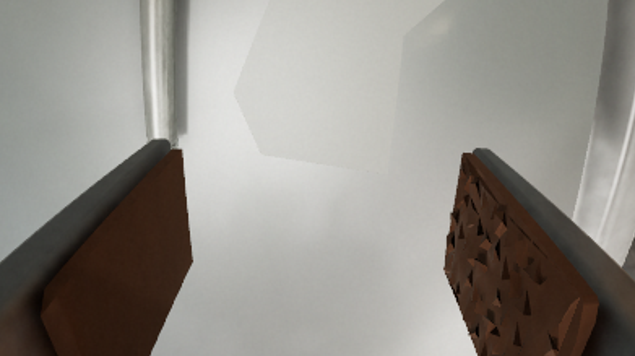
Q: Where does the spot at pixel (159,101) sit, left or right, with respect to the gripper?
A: left
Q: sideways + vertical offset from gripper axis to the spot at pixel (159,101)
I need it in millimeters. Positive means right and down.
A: [-89, 11]
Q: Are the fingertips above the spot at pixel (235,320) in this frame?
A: yes
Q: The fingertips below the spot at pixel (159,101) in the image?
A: yes
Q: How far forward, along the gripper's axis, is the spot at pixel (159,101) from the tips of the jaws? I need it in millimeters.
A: 163
